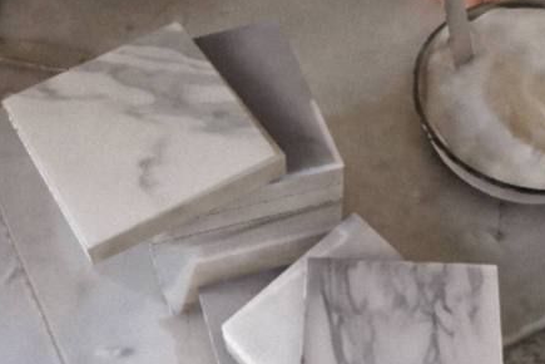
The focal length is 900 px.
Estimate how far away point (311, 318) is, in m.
0.449
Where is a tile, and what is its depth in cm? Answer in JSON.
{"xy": [336, 192], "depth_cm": 46.4}
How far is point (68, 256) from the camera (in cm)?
54.9
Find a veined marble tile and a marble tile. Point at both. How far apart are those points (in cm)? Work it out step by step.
Veined marble tile: pixel (397, 347), depth ≈ 44.2 cm
Marble tile: pixel (167, 156), depth ≈ 43.0 cm
Gap in the image plane ≈ 14.5 cm
Depth gap = 44.2 - 43.0 = 1.2 cm
Distance = sqrt(gap in the image plane^2 + depth gap^2) = sqrt(14.5^2 + 1.2^2) = 14.5 cm
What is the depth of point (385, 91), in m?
0.613
